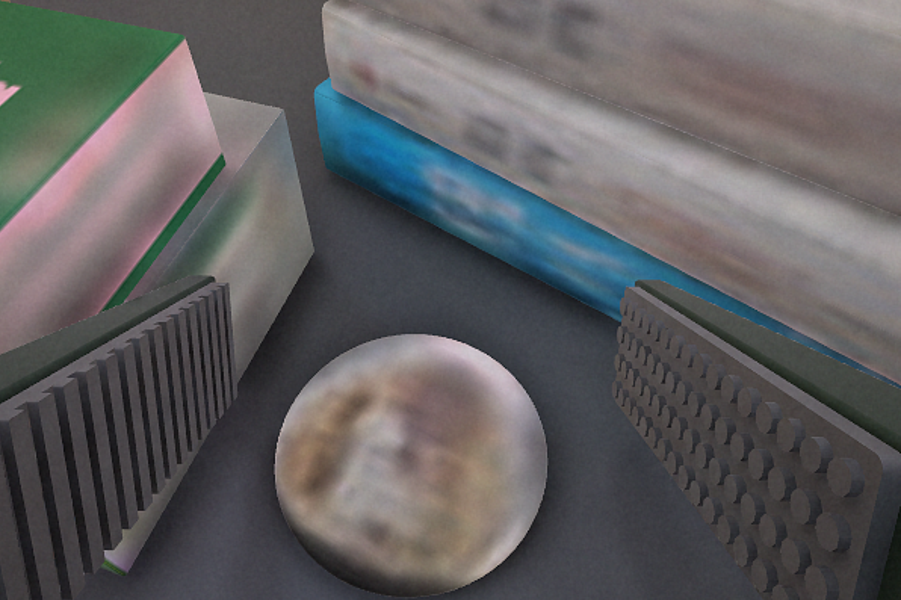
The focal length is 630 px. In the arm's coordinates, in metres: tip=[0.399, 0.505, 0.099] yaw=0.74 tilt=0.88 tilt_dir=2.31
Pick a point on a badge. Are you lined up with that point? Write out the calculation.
Badge: pixel (375, 426)
Where the gripper would land if it went straight down: (423, 397)
Gap right in the picture: about -0.010 m
Gap up in the picture: about -0.007 m
Picture right, in the arm's axes = (cos(yaw), sin(yaw)) = (cos(0.74), sin(0.74)) = (0.738, 0.674)
Picture up, in the arm's axes = (-sin(yaw), cos(yaw)) = (-0.674, 0.738)
Move = gap right * picture right + gap up * picture up = -0.010 * (0.738, 0.674) + (-0.007) * (-0.674, 0.738) = (-0.003, -0.012) m
New position = tip + move = (0.399, 0.505) + (-0.003, -0.012) = (0.396, 0.493) m
Length of the move = sqrt((-0.003)^2 + (-0.012)^2) = 0.012 m
Lined up (within 0.02 m)? 0.012 < 0.02, so yes
